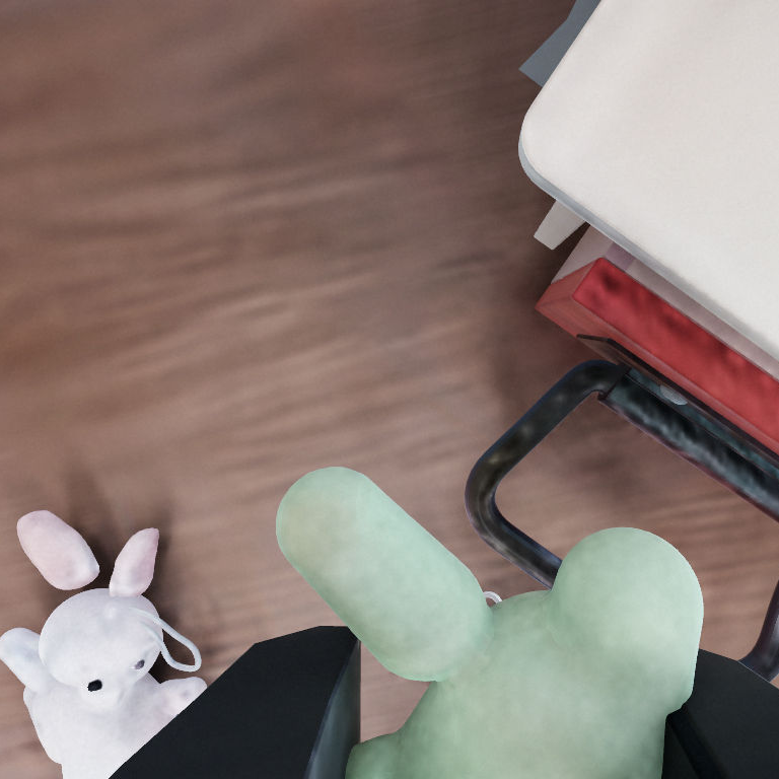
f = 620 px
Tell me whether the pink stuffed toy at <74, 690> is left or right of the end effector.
left
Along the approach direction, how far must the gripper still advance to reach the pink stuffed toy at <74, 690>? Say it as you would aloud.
eleven centimetres
